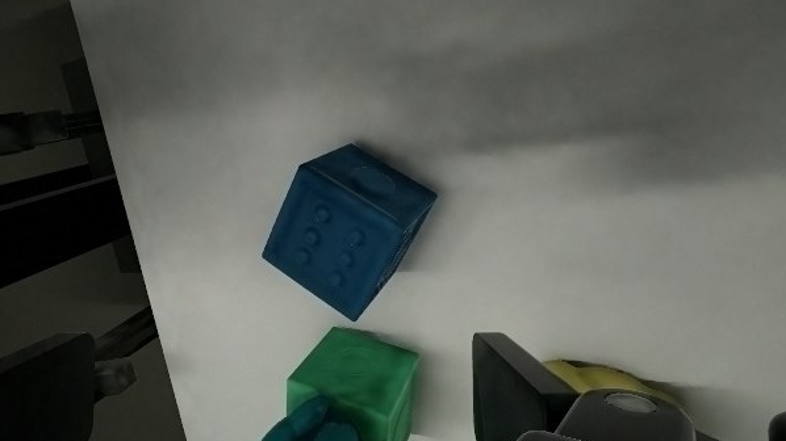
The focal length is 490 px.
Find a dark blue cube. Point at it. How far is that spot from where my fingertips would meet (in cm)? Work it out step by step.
Where the fingertips would meet: at (289, 366), depth ≈ 10.9 cm
Dark blue cube: at (376, 223), depth ≈ 20.2 cm
Ahead = object depth - fingertip depth = 20.2 - 10.9 = 9.3 cm
Right of the fingertips ≈ 2.4 cm
Down from the fingertips ≈ -2.2 cm
Distance = sqrt(ahead^2 + right^2 + down^2) = sqrt(9.3^2 + 2.4^2 + (-2.2)^2) = 9.9 cm
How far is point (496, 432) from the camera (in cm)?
8.4
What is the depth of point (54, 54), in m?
1.441
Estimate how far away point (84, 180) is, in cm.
117.8
